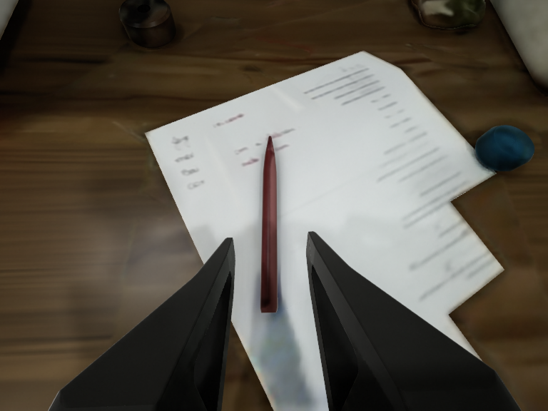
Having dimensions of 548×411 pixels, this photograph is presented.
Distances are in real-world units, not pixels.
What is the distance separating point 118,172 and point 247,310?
123 millimetres

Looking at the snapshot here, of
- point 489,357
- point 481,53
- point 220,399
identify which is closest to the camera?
point 220,399

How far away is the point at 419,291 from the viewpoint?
0.495ft

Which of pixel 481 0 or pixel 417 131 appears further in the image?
pixel 481 0

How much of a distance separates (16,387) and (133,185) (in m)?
0.12

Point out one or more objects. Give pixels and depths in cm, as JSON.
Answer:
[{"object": "dark red pen", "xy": [267, 272], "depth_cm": 14.2}]

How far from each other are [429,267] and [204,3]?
0.29 meters

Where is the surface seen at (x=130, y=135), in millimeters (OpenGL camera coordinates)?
(-101, 50, -182)

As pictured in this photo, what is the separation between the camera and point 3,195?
0.527 feet

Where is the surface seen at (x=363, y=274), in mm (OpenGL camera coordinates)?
(53, -41, -153)

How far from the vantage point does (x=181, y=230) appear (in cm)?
15.8

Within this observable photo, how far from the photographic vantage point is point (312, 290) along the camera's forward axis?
105 millimetres

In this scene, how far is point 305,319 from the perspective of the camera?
0.466 feet

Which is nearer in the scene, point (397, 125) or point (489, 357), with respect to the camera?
point (489, 357)

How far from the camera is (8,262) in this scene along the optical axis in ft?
0.48

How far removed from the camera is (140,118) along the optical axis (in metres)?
0.19

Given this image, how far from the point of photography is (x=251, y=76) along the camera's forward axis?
20.9 cm

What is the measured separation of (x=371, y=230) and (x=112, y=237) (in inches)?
6.28
